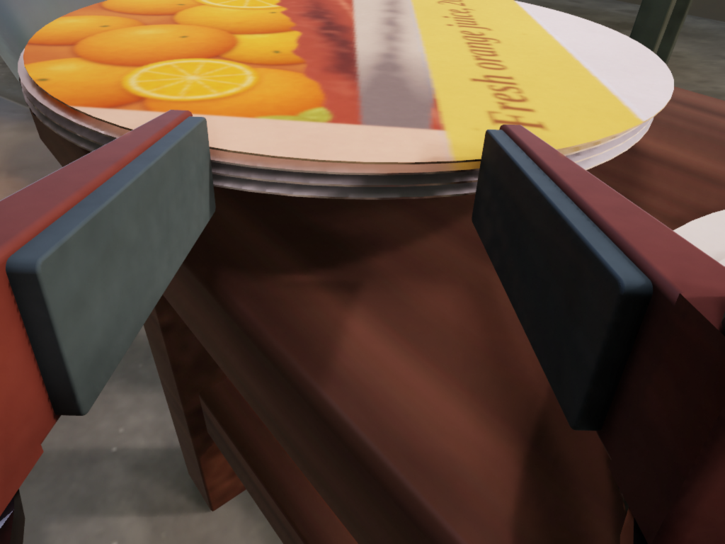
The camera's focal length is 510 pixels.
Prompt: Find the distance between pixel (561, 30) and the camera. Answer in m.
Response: 0.194 m

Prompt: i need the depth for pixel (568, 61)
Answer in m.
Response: 0.160 m

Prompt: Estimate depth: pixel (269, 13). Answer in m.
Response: 0.194 m

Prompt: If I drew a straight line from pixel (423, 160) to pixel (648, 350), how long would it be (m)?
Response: 0.062 m

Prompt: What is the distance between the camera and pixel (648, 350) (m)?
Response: 0.048 m

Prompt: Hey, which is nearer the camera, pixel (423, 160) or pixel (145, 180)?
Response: pixel (145, 180)

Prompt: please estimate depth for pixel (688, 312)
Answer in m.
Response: 0.043 m

